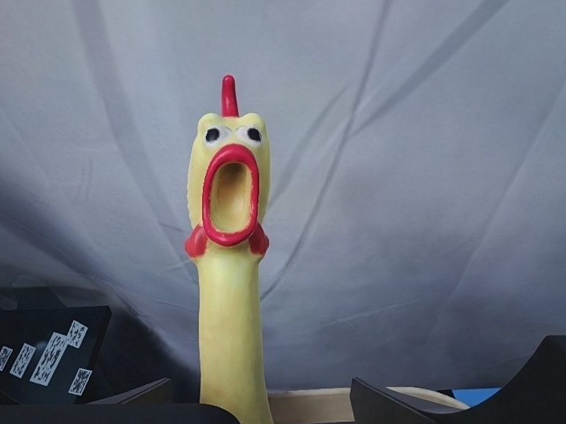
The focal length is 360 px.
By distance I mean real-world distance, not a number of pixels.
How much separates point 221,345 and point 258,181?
6.1 centimetres

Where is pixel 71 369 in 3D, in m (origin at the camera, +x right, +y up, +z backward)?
(-0.253, -0.188, -0.435)

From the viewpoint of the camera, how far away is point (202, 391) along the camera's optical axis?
13.8 cm

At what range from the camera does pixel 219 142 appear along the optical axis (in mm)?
128

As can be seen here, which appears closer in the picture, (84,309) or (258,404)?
(258,404)

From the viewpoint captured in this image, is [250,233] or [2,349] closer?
[250,233]

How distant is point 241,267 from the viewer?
0.443ft

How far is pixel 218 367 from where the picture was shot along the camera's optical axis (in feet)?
0.435

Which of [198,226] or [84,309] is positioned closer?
[198,226]

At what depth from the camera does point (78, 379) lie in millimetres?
426

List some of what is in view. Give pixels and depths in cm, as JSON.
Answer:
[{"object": "yellow rubber chicken", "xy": [238, 252], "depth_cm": 13.5}]

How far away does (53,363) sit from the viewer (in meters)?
0.439

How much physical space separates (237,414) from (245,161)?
9.1 centimetres

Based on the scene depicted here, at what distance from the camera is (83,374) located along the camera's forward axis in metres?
0.430

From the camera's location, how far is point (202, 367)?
0.138 m

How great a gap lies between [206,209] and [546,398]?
10.3 centimetres

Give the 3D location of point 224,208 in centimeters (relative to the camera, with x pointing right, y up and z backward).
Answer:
(-2.2, 0.1, -13.4)

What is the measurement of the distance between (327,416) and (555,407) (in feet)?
0.468
